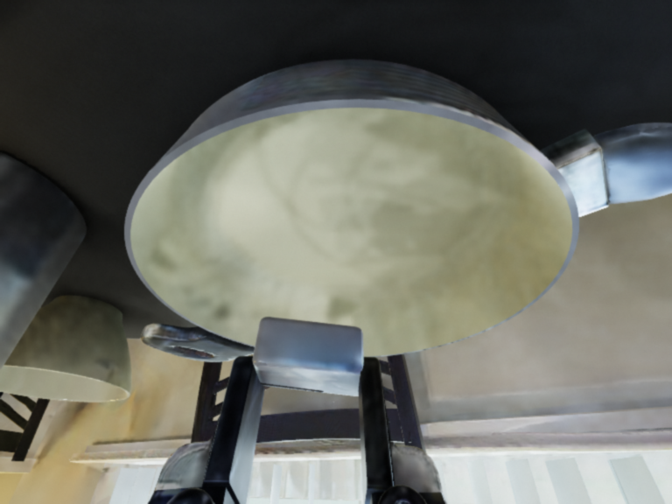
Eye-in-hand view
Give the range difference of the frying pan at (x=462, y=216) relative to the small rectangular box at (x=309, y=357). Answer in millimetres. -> 154 mm.
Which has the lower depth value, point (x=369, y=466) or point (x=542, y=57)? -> Point (x=369, y=466).
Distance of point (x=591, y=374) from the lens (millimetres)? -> 492 mm.
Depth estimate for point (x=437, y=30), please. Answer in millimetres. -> 153 mm.
